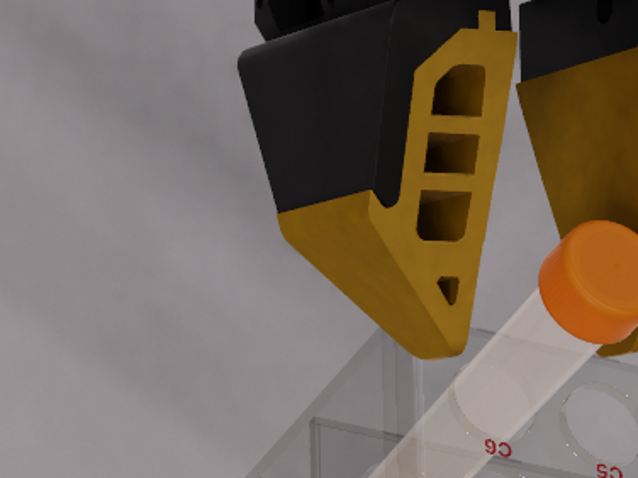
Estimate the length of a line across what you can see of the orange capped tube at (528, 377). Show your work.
True size ≈ 1.6 cm
Opposite edges: (488, 341), (551, 397)
Size in pixels = √((551 - 488)² + (397 - 341)²) = 84 px
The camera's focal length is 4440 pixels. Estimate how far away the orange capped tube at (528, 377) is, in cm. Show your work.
Distance = focal length × true size / size in pixels = 4440 × 1.6 / 84 = 84.6 cm
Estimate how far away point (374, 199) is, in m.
0.801
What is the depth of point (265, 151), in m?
0.834
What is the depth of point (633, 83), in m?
0.838
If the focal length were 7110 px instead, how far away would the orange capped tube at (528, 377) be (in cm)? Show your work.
Distance = focal length × true size / size in pixels = 7110 × 1.6 / 84 = 135.4 cm
